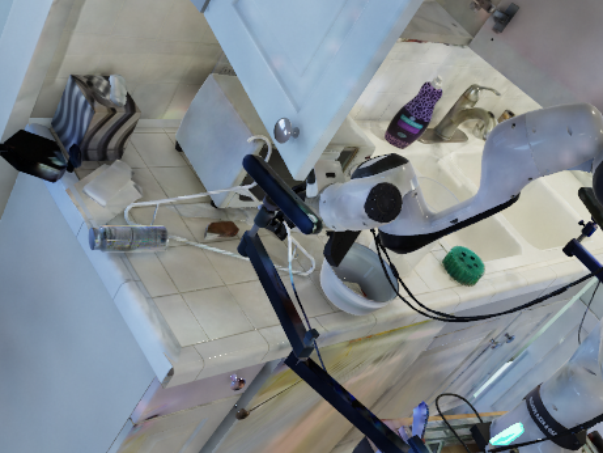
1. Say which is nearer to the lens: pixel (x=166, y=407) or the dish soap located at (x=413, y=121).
Pixel (x=166, y=407), it seems.
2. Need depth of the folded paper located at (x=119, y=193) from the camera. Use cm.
Estimated at 165 centimeters.
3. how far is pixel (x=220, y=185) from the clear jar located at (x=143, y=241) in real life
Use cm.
It's about 26 centimeters.
